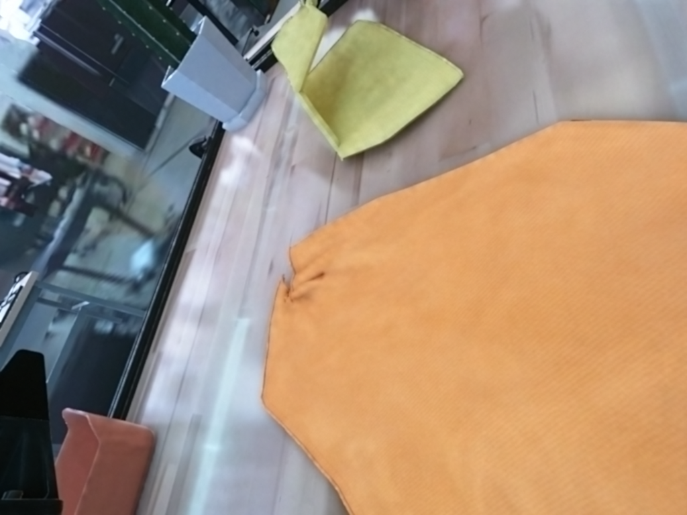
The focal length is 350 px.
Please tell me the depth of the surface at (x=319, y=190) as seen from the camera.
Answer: Roughly 408 millimetres from the viewpoint.
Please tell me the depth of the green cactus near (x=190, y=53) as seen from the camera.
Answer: Roughly 569 millimetres from the viewpoint.
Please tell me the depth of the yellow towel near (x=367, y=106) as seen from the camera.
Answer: Roughly 387 millimetres from the viewpoint.
